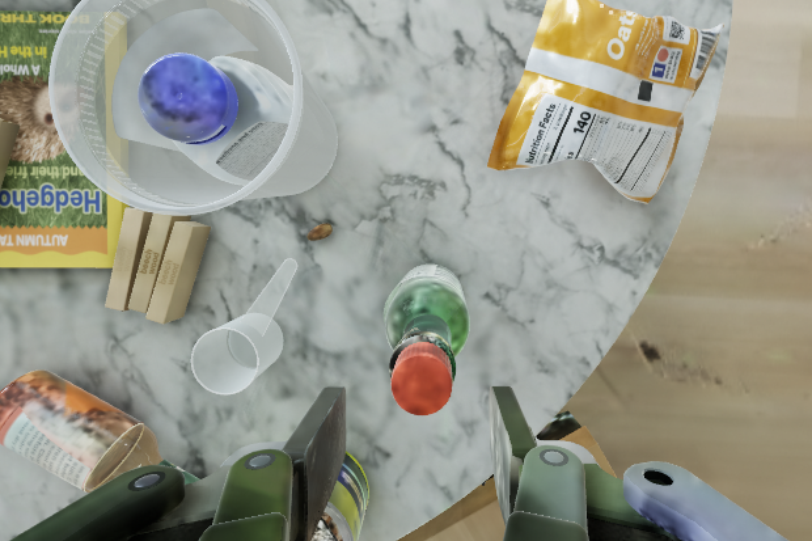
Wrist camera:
Euclidean distance to the snack packet at (639, 76) from fingertips - 0.229 meters
the white measuring scoop at (218, 356) horizontal side vs hand - Left
TCP delta to the spot at pixel (309, 32) - Left: 0.094 meters, up: 0.202 meters, forward: 0.208 meters
vertical error from the gripper axis to the green bottle at (424, 311), wrist view - Up: 0.011 meters
